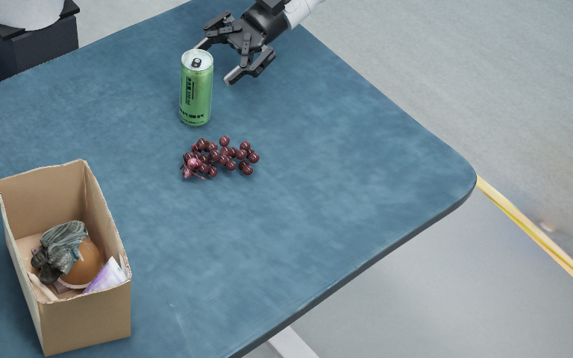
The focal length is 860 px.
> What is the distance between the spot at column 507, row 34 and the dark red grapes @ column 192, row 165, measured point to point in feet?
6.3 feet
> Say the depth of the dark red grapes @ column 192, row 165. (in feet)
4.8 feet
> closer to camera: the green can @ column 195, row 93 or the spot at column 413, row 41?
The green can @ column 195, row 93
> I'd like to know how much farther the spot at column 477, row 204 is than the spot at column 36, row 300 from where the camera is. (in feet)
4.6 feet
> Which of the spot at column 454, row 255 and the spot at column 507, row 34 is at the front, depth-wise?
The spot at column 454, row 255
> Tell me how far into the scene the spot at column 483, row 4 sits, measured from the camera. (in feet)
10.4 feet
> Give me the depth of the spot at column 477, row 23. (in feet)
10.1 feet
